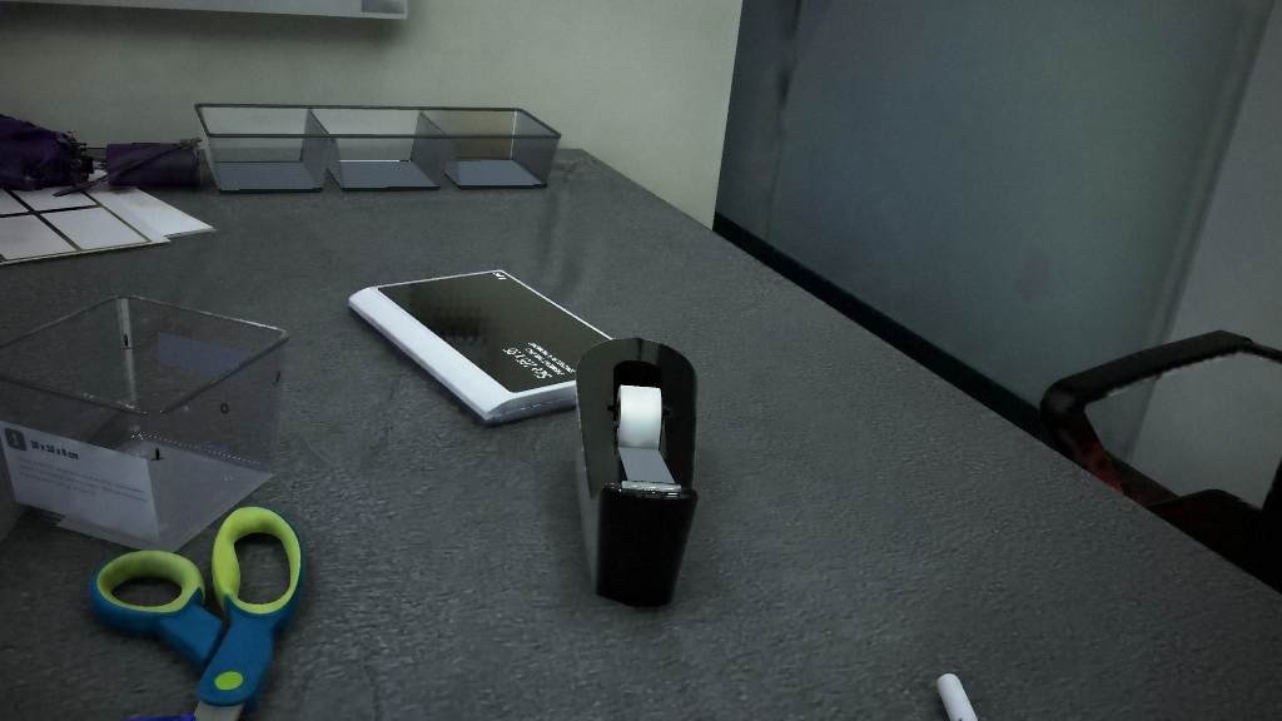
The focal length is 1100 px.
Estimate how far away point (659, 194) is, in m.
1.352
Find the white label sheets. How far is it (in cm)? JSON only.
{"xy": [107, 224], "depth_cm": 86.3}
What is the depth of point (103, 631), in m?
0.435
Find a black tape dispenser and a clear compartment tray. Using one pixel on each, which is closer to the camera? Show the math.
Black tape dispenser: at (654, 497), depth ≈ 45.0 cm
Clear compartment tray: at (288, 145), depth ≈ 97.2 cm
Comparison: 45.0 < 97.2
Answer: black tape dispenser
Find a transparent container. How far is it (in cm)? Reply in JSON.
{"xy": [125, 396], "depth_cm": 55.8}
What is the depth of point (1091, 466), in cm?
114.2
